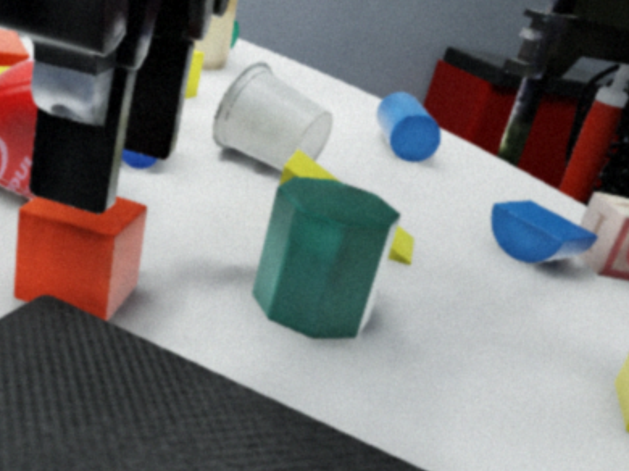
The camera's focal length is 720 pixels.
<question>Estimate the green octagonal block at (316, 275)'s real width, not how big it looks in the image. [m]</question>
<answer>0.04 m</answer>
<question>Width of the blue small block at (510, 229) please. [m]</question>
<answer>0.04 m</answer>
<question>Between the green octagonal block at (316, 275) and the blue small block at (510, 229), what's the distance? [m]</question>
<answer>0.15 m</answer>
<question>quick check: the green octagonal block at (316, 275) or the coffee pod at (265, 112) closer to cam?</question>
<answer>The green octagonal block</answer>
